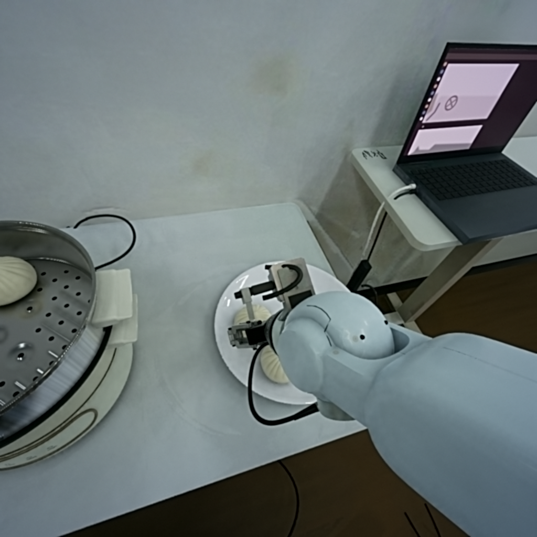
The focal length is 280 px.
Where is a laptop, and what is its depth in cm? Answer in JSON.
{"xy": [440, 139], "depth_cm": 67.4}
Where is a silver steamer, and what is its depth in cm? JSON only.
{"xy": [55, 258], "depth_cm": 46.8}
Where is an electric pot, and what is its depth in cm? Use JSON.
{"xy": [39, 450], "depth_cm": 38.3}
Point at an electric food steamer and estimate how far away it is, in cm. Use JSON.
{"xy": [28, 435], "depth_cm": 34.3}
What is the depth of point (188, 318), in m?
0.58
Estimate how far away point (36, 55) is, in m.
0.46
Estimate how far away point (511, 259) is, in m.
1.77
